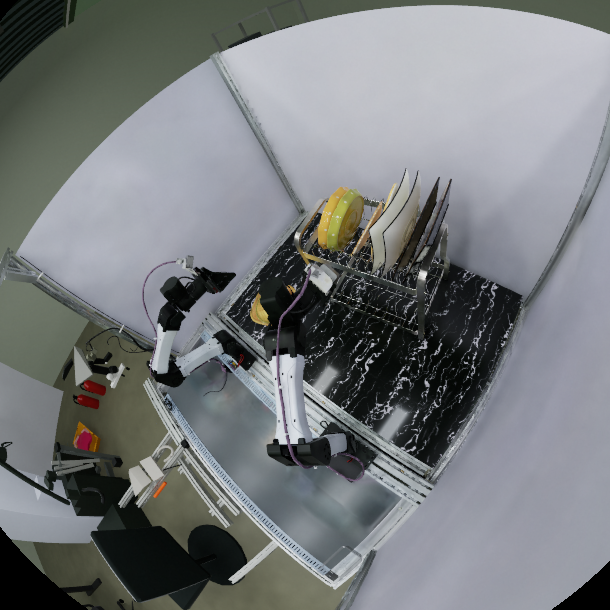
The square plate at (434, 231) sits 52.2 centimeters from the camera.
The distance separating the spot at (286, 100) and the yellow orange plate at (327, 219) is roughly 52.0 centimeters.
From where the picture was taken, the white plate at (395, 234) is about 55.5 centimeters away.
